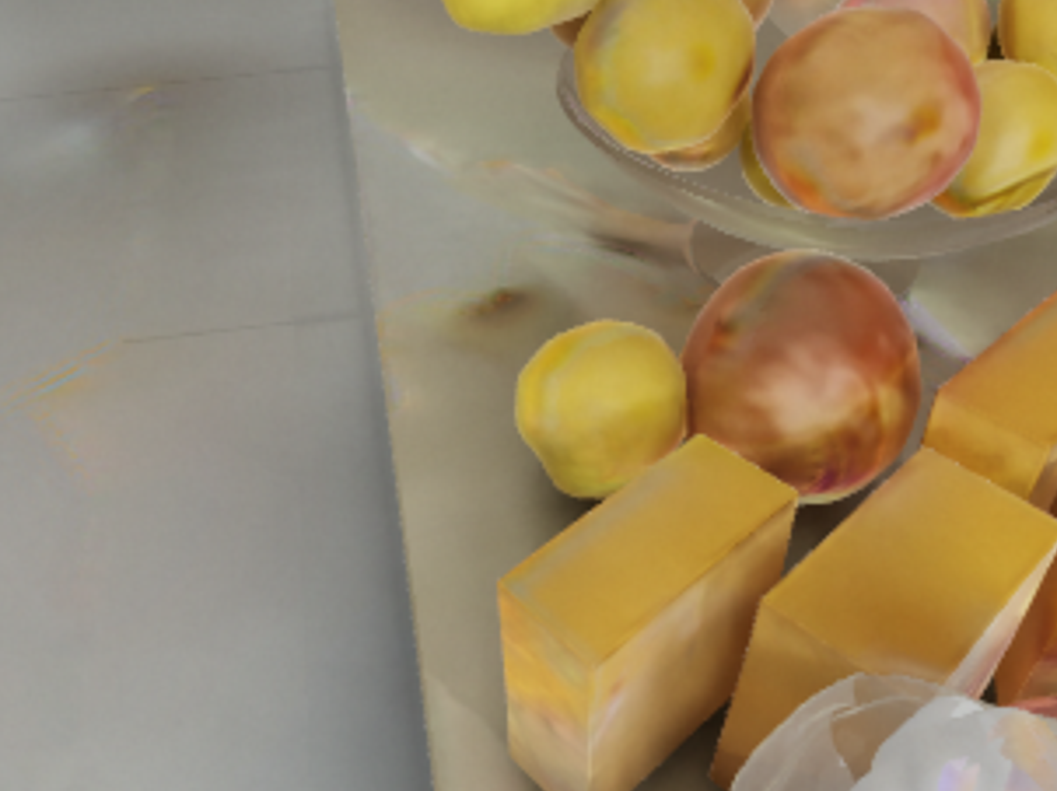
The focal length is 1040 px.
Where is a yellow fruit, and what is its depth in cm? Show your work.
Pixel: (582, 397)
Opposite edges: (533, 451), (672, 353)
Size in the image = sqrt((672 - 533)^2 + (451 - 353)^2) = 170 px
True size ≈ 6.4 cm
Depth = focal length * true size / size in the image = 1040 * 6.4 / 170 = 39.2 cm
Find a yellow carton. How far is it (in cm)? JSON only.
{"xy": [645, 575], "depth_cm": 29.4}
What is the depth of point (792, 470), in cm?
38.3
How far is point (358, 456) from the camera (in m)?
1.147
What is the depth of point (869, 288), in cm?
37.3
